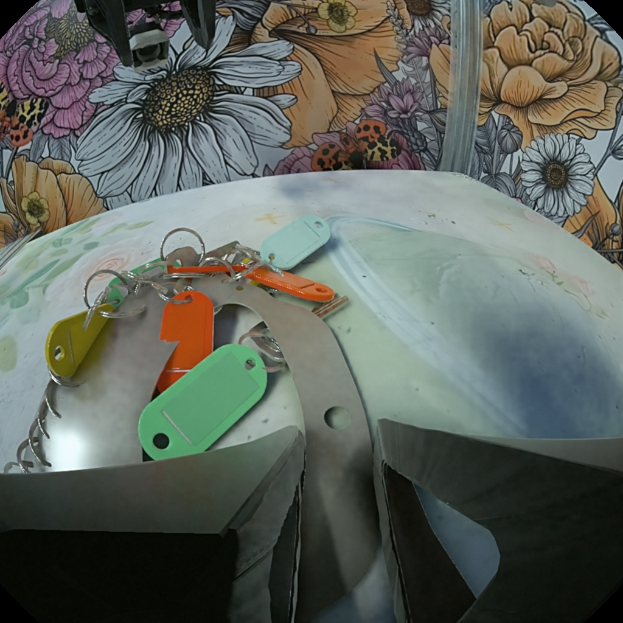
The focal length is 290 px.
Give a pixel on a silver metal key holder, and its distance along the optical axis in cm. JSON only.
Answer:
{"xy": [103, 417], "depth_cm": 7.2}

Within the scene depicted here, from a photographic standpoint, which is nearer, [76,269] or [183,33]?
[76,269]

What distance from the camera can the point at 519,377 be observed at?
9.5 cm

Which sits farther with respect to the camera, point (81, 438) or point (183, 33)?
point (183, 33)

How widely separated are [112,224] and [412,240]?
0.977ft

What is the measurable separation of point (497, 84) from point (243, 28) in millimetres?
388

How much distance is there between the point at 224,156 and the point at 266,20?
20.9 cm

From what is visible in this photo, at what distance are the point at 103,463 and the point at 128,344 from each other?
1.95 inches

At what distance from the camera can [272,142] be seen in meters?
0.353

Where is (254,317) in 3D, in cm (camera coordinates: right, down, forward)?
(-2.6, 0.3, 12.7)

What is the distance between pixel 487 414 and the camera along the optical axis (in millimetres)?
85

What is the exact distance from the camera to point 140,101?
25.7 cm

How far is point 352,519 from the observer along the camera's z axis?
6.1 cm

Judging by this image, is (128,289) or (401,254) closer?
(128,289)

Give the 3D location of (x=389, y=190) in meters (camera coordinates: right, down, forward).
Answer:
(0.084, -0.132, 0.282)

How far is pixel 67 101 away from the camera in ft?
0.690

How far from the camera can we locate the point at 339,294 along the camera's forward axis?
0.140m

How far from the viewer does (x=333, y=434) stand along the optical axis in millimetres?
80
